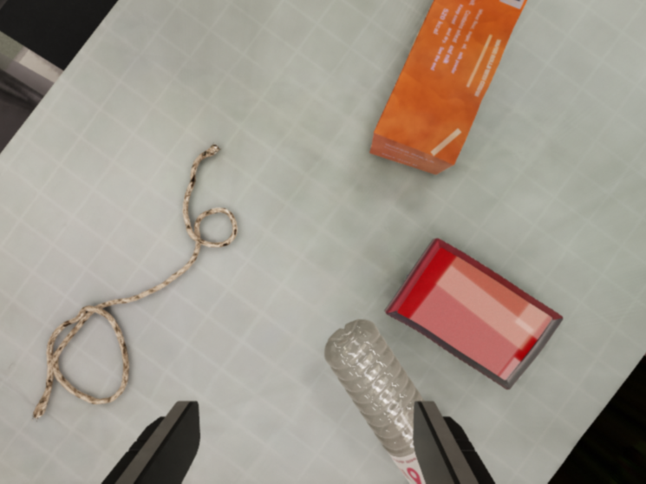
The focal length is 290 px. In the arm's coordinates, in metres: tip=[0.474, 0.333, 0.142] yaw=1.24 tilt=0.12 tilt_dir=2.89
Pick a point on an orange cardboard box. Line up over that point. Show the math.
Orange cardboard box: pixel (432, 134)
Spot straight below the gripper: (321, 302)
Gap right in the picture ≈ 0.108 m
Gap up in the picture ≈ 0.170 m
Picture right, in the arm's axes = (cos(yaw), sin(yaw)) = (cos(1.24), sin(1.24)) = (0.325, 0.946)
Picture up, in the arm's axes = (-sin(yaw), cos(yaw)) = (-0.946, 0.325)
Move = gap right × picture right + gap up × picture up = 0.108 × (0.325, 0.946) + 0.170 × (-0.946, 0.325) = (-0.126, 0.157) m
New position = tip + move = (0.474, 0.333) + (-0.126, 0.157) = (0.348, 0.490) m
Distance to move = √((-0.126)² + 0.157²) = 0.201 m
Already lined up (within 0.02 m)? 0.201 ≥ 0.02, so no
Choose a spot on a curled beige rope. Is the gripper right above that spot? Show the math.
Curled beige rope: pixel (99, 310)
Spot straight below the gripper: (321, 302)
Gap right in the picture ≈ -0.240 m
Gap up in the picture ≈ -0.005 m
Picture right, in the arm's axes = (cos(yaw), sin(yaw)) = (cos(1.24), sin(1.24)) = (0.325, 0.946)
Picture up, in the arm's axes = (-sin(yaw), cos(yaw)) = (-0.946, 0.325)
Move = gap right × picture right + gap up × picture up = -0.240 × (0.325, 0.946) + (-0.005) × (-0.946, 0.325) = (-0.073, -0.229) m
New position = tip + move = (0.474, 0.333) + (-0.073, -0.229) = (0.401, 0.104) m
Distance to move = √((-0.073)² + (-0.229)²) = 0.240 m
Lined up (within 0.02 m)? 0.240 ≥ 0.02, so no
